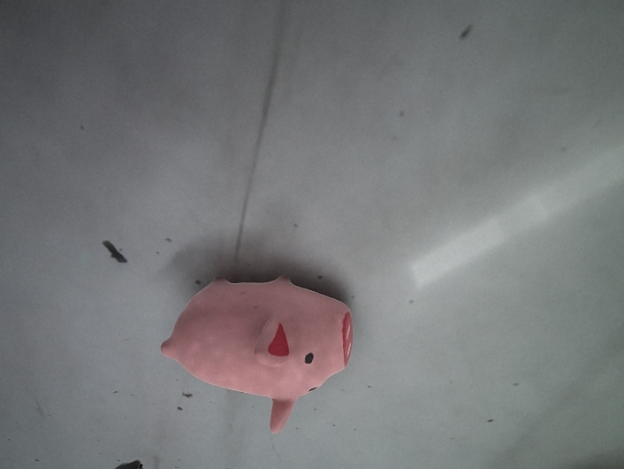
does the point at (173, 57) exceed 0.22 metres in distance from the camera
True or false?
false
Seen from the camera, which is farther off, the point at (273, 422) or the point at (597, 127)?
The point at (273, 422), by depth.
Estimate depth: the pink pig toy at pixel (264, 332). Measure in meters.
About 0.117 metres from the camera.
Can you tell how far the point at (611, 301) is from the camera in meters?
0.118 metres from the camera.
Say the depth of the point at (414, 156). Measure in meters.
Close to 0.109 metres.
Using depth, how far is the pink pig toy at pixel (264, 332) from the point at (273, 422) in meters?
About 0.028 metres apart.
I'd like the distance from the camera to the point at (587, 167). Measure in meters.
I'd estimate 0.101 metres.
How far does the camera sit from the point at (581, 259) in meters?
Looks like 0.114 metres.
